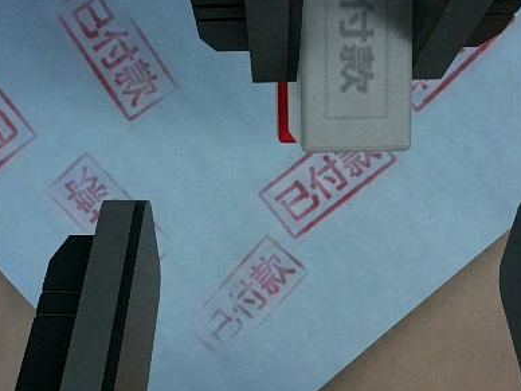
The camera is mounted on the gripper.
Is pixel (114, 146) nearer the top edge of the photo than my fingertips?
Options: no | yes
yes
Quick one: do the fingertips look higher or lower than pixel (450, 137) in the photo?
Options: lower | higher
lower
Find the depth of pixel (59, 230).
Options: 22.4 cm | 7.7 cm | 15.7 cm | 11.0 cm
22.4 cm
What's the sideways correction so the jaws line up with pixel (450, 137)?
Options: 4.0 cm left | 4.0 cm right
4.0 cm right
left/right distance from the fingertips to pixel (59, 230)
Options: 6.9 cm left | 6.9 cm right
6.9 cm left
